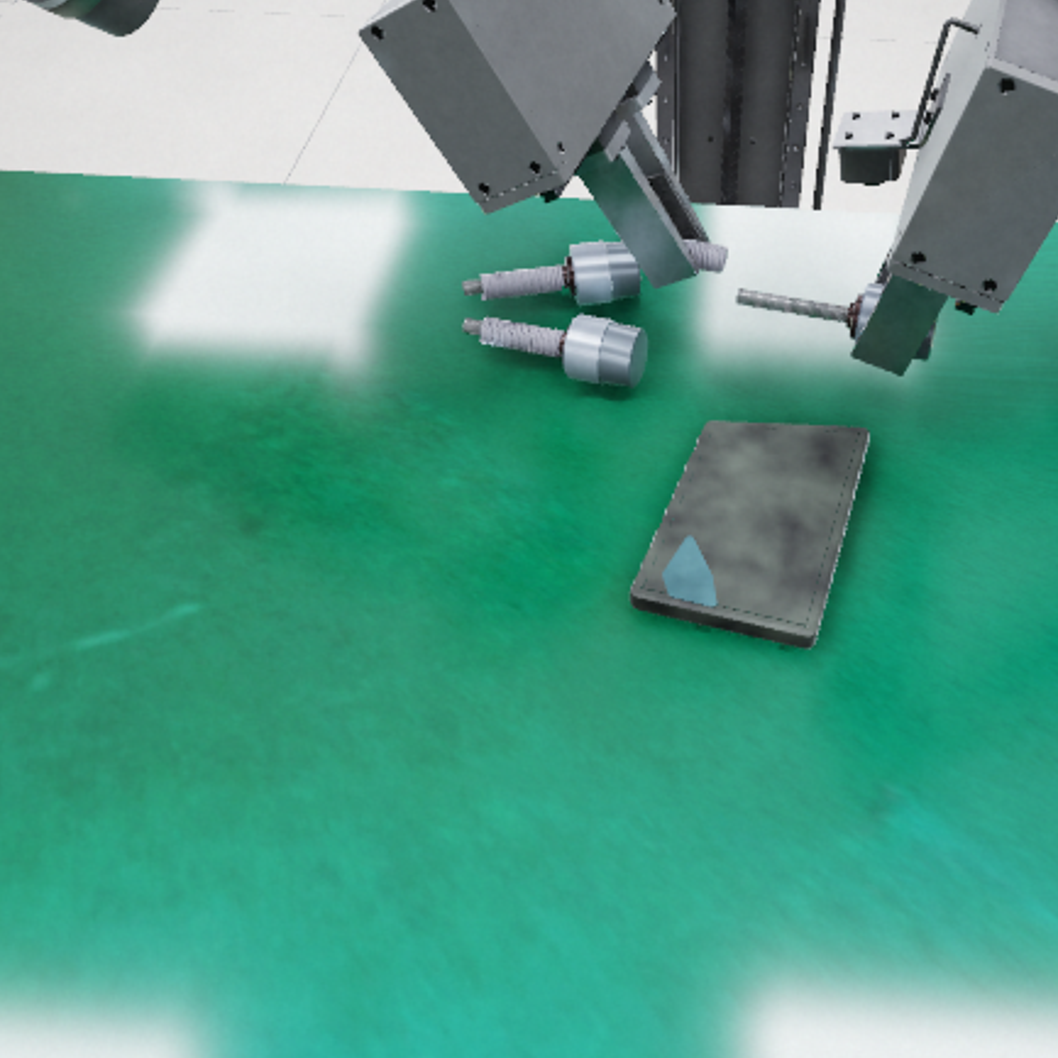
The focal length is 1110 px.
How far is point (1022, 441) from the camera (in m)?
0.538
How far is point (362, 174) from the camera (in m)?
2.011
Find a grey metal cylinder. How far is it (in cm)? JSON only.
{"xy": [822, 311], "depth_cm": 51.2}
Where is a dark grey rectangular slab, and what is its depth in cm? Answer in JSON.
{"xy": [748, 563], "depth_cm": 47.2}
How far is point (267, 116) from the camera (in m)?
2.140
